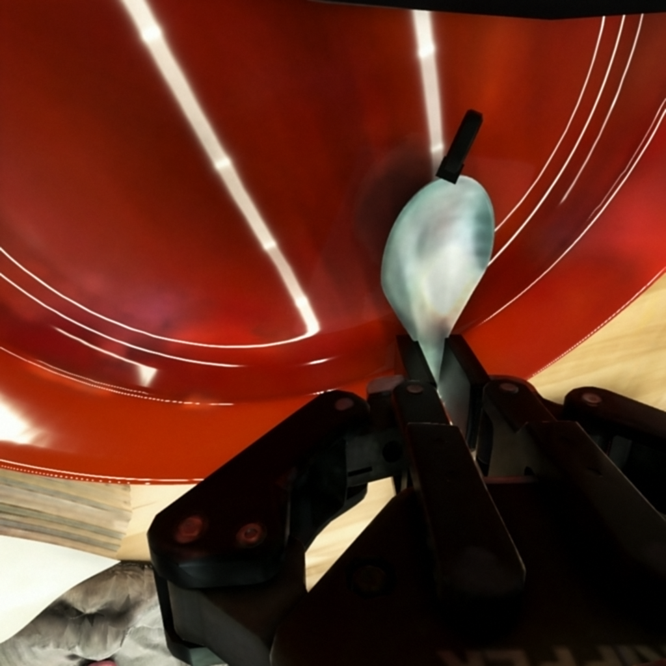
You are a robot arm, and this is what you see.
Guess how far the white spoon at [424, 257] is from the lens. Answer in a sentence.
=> From the viewpoint of this photo, the white spoon at [424, 257] is 14.7 centimetres away.
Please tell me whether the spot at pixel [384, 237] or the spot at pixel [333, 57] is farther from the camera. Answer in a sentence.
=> Comparing the spot at pixel [333, 57] and the spot at pixel [384, 237], the more distant object is the spot at pixel [384, 237].
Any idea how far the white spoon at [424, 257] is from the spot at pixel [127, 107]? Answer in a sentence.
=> As the crow flies, the white spoon at [424, 257] to the spot at pixel [127, 107] is 8.7 centimetres.
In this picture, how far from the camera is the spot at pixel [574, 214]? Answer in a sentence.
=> The distance from the camera to the spot at pixel [574, 214] is 15.3 centimetres.
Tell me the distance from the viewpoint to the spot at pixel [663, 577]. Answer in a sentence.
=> The estimated depth of the spot at pixel [663, 577] from the camera is 6.4 centimetres.
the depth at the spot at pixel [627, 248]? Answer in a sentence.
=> In this image, the depth of the spot at pixel [627, 248] is roughly 15.7 centimetres.
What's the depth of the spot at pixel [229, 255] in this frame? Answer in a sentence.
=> In this image, the depth of the spot at pixel [229, 255] is roughly 13.8 centimetres.
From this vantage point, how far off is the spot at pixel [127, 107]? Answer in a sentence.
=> Looking through the camera, the spot at pixel [127, 107] is about 10.4 centimetres away.
